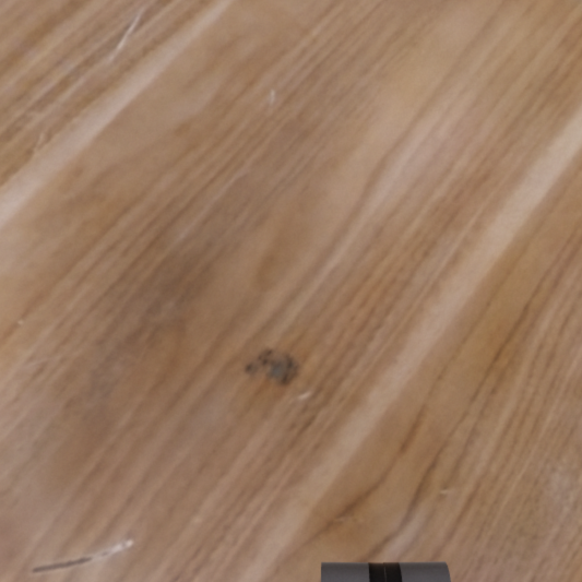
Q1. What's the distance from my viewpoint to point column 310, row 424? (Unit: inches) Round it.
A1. 16 in.

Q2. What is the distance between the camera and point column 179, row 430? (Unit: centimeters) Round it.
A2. 40 cm.

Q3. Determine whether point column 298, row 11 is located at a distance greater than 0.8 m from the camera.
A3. No.

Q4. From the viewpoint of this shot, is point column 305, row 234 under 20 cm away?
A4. No.

